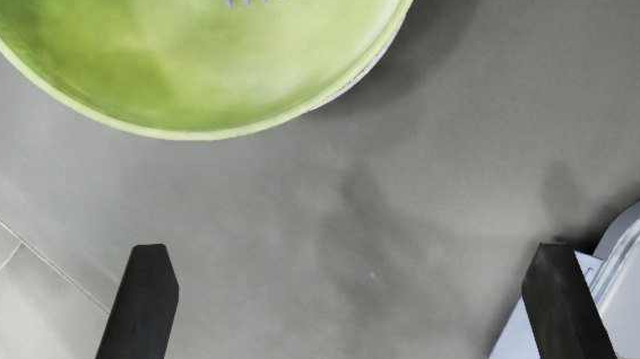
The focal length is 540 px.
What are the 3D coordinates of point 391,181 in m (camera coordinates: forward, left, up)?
(0.255, -0.034, -0.001)

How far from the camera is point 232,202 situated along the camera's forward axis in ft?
0.865

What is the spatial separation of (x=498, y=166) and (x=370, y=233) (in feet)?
0.222

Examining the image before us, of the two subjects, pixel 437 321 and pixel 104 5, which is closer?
pixel 104 5

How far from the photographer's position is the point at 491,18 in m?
0.238

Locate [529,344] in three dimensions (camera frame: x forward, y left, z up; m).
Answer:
(0.253, -0.099, -0.078)

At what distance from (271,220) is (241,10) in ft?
0.321

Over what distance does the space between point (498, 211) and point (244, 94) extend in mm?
131

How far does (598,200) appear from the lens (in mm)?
249

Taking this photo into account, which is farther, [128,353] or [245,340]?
[245,340]

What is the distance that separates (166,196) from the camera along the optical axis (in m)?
0.266

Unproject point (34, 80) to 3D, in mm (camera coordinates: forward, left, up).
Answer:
(160, 83, 29)

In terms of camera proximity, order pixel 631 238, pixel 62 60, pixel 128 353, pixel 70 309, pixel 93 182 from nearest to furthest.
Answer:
pixel 128 353, pixel 62 60, pixel 631 238, pixel 93 182, pixel 70 309

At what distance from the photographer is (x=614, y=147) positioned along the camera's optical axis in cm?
24.4

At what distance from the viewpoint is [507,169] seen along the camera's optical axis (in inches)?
9.85

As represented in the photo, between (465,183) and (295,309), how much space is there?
4.10 inches

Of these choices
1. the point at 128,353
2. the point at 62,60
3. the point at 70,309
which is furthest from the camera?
the point at 70,309

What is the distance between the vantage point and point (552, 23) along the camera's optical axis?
236 millimetres

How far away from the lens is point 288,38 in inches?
8.88

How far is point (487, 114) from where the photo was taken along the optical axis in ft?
0.807

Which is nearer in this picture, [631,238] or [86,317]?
[631,238]

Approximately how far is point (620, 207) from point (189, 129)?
0.658ft

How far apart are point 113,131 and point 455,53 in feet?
0.536
